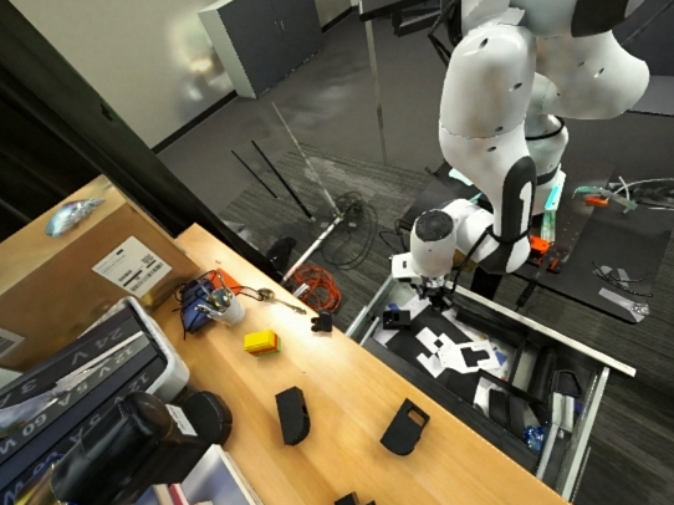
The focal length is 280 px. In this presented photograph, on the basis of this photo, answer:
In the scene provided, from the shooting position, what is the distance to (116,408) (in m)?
0.408

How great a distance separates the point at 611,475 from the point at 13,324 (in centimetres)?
185.7

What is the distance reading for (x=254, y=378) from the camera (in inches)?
24.73

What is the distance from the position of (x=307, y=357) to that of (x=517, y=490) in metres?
0.389

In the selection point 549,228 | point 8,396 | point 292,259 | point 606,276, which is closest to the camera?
point 8,396

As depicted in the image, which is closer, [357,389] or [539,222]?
[357,389]

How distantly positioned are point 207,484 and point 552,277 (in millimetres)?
877

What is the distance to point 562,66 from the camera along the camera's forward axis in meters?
0.472

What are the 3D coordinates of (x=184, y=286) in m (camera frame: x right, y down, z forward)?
(-0.460, 0.090, 0.792)

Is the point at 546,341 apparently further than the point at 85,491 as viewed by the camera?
Yes

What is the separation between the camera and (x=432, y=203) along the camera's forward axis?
3.238ft

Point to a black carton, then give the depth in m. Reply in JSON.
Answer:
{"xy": [31, 433], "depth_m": 0.466}

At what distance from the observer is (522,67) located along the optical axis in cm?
32.2

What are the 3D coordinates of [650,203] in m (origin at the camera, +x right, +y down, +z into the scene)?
(0.820, -0.144, 0.807)

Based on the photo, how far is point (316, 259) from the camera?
6.423 feet

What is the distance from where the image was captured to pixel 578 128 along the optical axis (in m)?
1.017

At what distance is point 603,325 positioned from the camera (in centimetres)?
140.5

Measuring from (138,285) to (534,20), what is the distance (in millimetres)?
929
